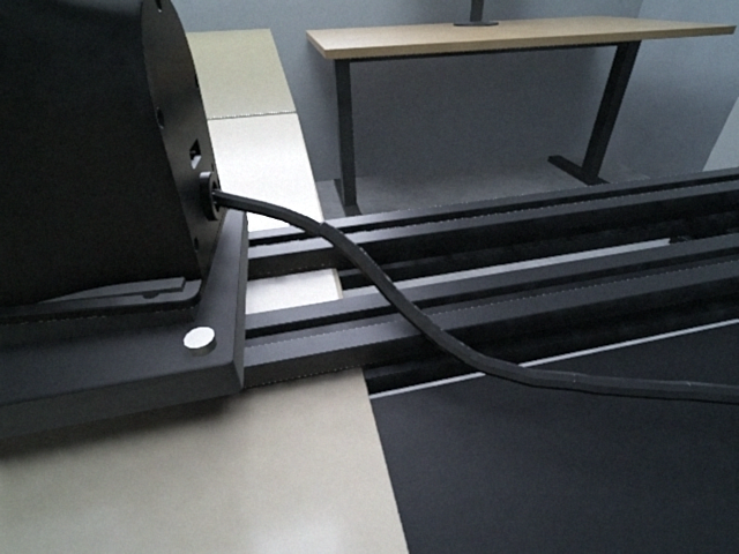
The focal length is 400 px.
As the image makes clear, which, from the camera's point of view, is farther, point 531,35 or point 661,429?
point 531,35

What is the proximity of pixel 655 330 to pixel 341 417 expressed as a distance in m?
0.150

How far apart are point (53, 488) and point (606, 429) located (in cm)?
18.5

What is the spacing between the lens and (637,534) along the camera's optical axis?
11.5 centimetres

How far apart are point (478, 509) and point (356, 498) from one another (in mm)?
38

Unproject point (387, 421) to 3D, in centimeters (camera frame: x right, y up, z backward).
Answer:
(0.7, -5.4, -14.7)

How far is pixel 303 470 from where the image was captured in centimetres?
12.6

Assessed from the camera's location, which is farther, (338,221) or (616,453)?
(338,221)

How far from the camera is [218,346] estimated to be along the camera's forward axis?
0.418 feet

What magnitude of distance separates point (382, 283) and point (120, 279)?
8.8cm

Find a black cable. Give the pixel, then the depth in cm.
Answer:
[666, 388], 13.1 cm

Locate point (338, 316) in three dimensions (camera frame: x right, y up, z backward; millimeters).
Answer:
(-12, -16, -161)

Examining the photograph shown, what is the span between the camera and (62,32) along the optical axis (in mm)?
94

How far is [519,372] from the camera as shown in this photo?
5.43 inches

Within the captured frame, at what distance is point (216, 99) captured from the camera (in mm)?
573

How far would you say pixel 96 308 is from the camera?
123mm

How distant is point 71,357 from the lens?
0.126 meters

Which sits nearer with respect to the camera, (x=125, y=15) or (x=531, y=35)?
(x=125, y=15)
